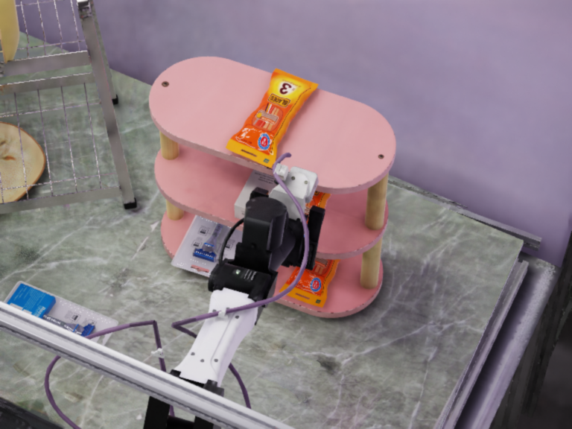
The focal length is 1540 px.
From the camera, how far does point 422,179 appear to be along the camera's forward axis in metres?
2.766

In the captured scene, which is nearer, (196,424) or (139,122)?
(196,424)

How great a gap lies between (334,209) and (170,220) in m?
0.342

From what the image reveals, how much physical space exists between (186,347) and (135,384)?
112.2 centimetres

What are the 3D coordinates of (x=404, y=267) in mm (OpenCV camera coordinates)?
(204, 92, 2663)

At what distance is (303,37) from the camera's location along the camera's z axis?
264.3 centimetres

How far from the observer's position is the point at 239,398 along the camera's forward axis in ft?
8.201

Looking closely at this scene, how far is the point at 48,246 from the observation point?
2.682 meters

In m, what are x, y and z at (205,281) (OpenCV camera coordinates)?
(-0.137, 0.116, 2.640)

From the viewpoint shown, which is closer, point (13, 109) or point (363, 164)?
point (363, 164)

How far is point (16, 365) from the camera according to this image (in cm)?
253.2

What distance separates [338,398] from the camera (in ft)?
8.205

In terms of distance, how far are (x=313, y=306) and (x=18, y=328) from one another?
1.164 m

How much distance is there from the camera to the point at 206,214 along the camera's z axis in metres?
2.490

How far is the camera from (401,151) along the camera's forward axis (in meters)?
2.739

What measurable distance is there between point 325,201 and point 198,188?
24.7cm

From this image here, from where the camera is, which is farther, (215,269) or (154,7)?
(154,7)
